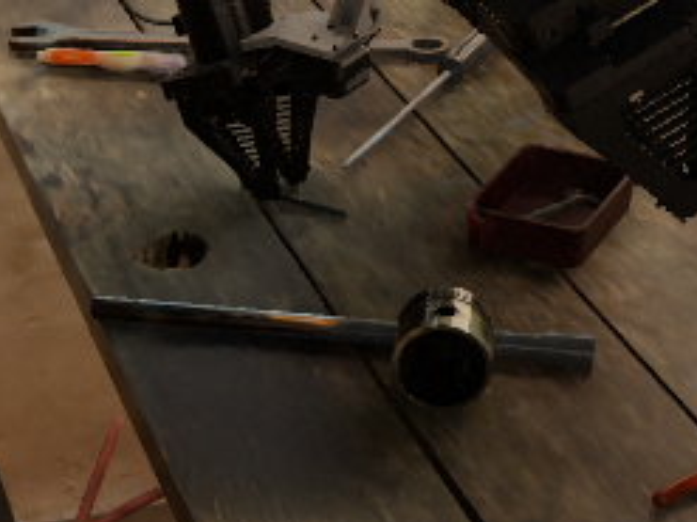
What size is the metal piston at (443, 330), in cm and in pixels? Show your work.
Actual size: about 6.9 cm
Edges: (443, 287), (443, 411)
Size in the image = 411 - 287 = 124 px
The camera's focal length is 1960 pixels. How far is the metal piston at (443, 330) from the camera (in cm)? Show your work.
Depth = focal length * actual size / size in the image = 1960 * 6.9 / 124 = 109.1 cm
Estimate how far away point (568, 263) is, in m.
1.23
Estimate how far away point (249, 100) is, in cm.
126.4
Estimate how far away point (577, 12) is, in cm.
60.8
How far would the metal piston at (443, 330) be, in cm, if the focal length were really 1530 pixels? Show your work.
Depth = focal length * actual size / size in the image = 1530 * 6.9 / 124 = 85.1 cm
